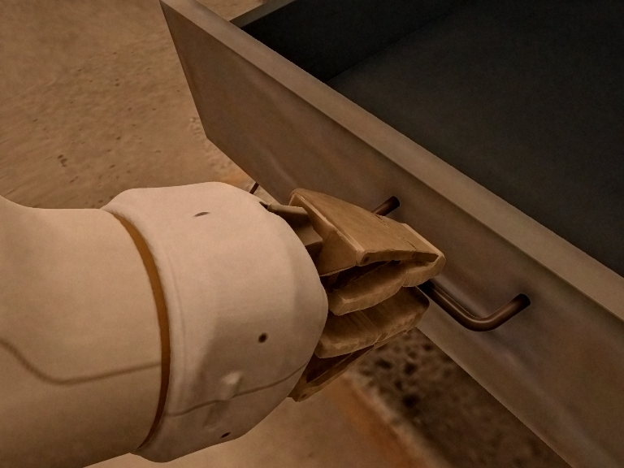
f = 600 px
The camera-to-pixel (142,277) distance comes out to 0.17 m.
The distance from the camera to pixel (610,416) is 0.28 m.
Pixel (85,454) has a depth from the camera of 0.17 m.
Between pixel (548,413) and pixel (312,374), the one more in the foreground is pixel (312,374).
